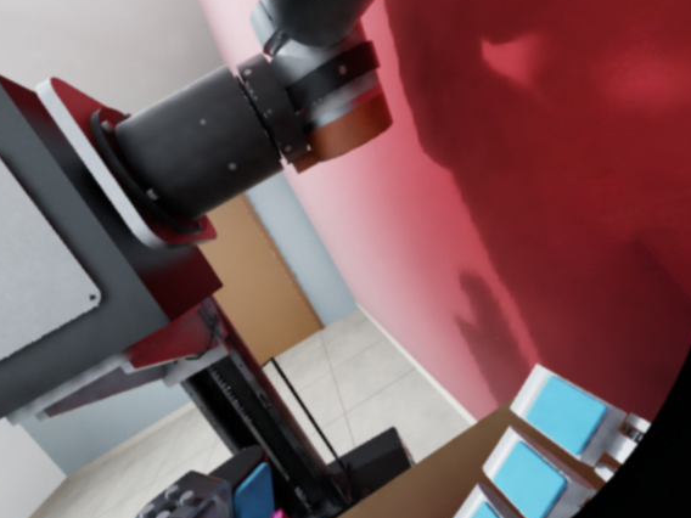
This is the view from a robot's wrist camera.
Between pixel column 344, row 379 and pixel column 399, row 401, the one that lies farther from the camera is pixel column 344, row 379.
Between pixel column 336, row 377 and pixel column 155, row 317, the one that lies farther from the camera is pixel column 336, row 377.
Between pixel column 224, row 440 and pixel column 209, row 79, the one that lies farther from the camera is pixel column 224, row 440.
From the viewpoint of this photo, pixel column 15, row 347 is 25.0 cm away.
